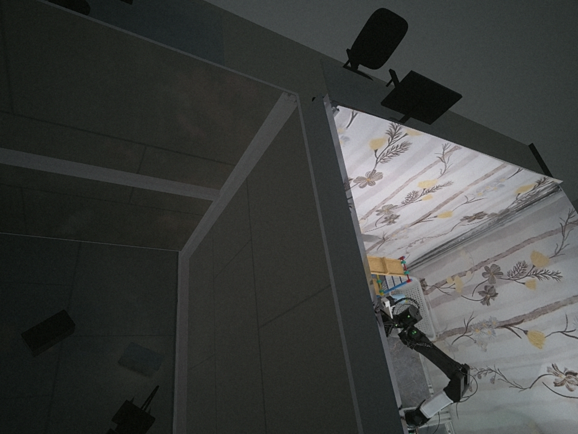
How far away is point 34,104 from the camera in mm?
838

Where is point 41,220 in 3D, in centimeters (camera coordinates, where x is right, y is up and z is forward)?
(-87.6, -1.3, 126.1)

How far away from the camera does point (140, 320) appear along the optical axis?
133.6 centimetres

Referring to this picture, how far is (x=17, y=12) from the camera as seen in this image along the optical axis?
0.660 meters

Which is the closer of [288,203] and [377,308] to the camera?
[377,308]

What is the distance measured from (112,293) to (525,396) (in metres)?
1.776

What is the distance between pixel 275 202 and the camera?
3.006ft

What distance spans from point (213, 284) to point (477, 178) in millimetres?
1115

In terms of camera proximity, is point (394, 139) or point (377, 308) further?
point (394, 139)

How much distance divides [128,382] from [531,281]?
1.697 m

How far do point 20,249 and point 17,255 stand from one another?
0.022m

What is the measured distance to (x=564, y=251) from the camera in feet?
4.920

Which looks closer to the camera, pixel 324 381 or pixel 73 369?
pixel 324 381

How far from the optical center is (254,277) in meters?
0.962

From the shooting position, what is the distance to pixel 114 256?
4.594 feet

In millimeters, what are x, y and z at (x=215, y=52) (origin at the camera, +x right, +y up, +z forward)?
(-493, 1110, 2404)

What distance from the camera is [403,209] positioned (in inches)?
62.75

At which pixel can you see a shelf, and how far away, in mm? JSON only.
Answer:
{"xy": [380, 263], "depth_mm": 1586}
